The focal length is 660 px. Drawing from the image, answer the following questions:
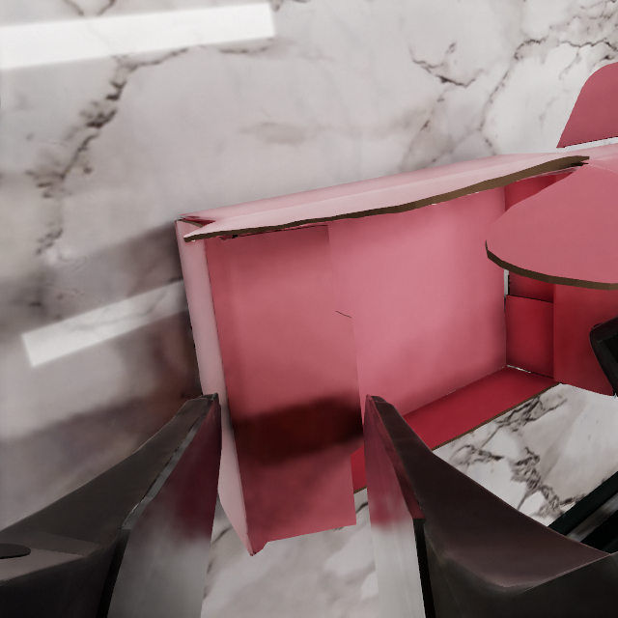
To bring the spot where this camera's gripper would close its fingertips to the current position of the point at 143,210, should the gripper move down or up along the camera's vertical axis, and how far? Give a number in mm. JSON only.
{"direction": "up", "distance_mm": 40}

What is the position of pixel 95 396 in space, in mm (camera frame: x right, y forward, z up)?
(-50, 154, -20)

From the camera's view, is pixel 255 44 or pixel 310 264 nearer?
pixel 310 264

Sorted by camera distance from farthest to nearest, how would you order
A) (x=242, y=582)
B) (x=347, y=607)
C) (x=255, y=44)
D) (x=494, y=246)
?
1. (x=347, y=607)
2. (x=242, y=582)
3. (x=255, y=44)
4. (x=494, y=246)

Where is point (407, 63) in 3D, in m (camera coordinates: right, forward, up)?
(0.029, 0.196, 0.073)

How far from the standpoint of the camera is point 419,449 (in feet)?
0.353

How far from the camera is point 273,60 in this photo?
16.8 centimetres

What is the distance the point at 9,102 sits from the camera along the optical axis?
0.133 metres

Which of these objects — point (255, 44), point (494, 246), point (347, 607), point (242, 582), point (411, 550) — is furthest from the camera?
point (347, 607)

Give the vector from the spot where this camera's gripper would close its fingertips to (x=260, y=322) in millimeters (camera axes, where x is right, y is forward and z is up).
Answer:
(-8, 4, 14)

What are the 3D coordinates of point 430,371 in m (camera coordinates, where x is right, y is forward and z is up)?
(0.041, 0.221, -0.021)

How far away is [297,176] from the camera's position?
0.179 m

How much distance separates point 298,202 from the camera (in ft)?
0.512

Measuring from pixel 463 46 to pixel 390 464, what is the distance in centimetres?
15.6

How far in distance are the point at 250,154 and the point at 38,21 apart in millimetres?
56

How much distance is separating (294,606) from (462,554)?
0.153 meters

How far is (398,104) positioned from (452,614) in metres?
0.160

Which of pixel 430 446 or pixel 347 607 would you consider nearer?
pixel 430 446

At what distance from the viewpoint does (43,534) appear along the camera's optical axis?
7.8 centimetres

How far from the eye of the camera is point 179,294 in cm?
16.3

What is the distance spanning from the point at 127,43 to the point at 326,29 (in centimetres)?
5.7

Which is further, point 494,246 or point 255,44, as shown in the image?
point 255,44

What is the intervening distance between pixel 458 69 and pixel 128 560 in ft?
0.593

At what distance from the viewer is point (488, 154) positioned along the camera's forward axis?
0.737 ft

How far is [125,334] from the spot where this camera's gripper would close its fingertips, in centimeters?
4.7

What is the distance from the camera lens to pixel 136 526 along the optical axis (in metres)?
0.084

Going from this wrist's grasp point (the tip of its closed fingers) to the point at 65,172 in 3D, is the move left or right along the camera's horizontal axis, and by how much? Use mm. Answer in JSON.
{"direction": "left", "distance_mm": 50}
